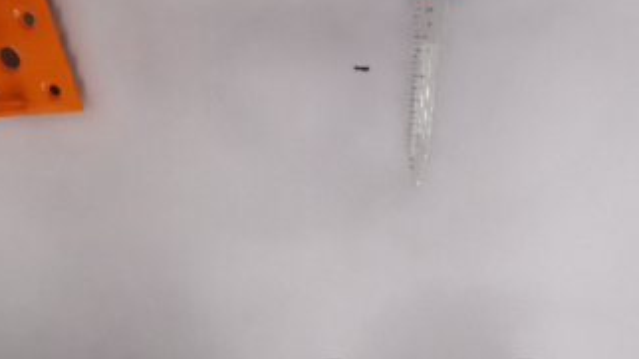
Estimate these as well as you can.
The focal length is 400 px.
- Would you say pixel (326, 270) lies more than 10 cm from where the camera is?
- yep
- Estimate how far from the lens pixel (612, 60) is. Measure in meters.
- 0.19 m
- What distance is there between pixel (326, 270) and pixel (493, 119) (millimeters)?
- 144 mm
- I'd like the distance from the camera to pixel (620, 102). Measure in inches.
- 8 in
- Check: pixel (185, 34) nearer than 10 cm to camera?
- nope
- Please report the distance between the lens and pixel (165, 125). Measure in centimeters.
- 27 cm
